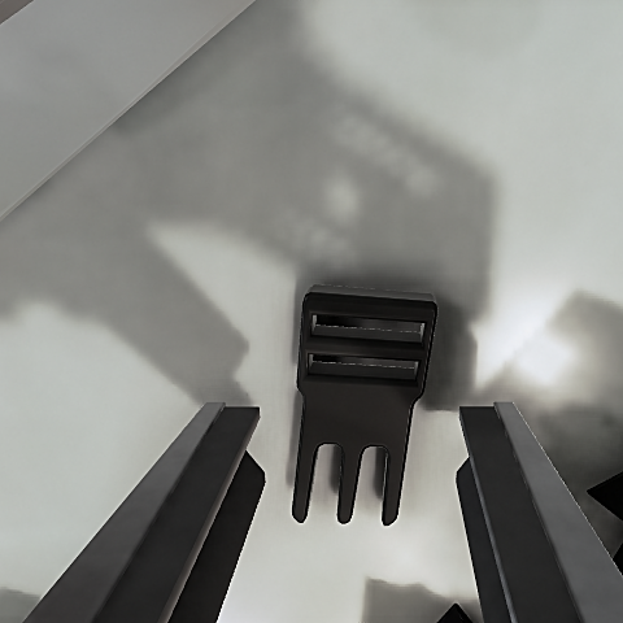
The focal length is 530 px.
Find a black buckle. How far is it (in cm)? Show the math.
Location: (357, 412)
Opposite edges: (302, 402), (412, 411)
Span in the image = sqrt((412 - 302)^2 + (411 - 402)^2) = 110 px
Actual span ≈ 2.6 cm
Distance from the camera = focal length * actual span / span in the image = 530 * 2.6 / 110 = 12.5 cm
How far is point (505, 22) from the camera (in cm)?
10.7
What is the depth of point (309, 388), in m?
0.123
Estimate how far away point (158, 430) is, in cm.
13.7
